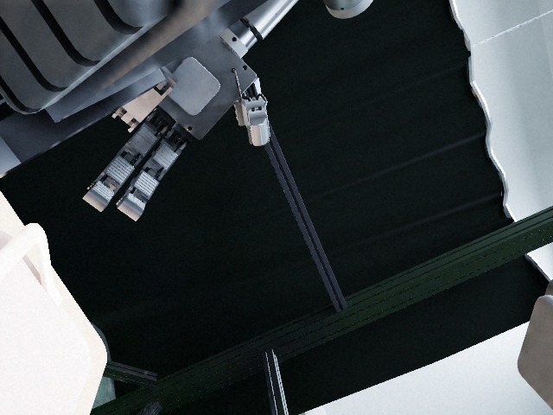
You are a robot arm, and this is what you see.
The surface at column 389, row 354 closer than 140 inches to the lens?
yep

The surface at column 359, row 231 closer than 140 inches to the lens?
yep

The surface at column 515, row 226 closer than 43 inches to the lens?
nope

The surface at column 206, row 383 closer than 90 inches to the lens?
yep

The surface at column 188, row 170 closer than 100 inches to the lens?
yep

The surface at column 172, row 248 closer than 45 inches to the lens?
nope

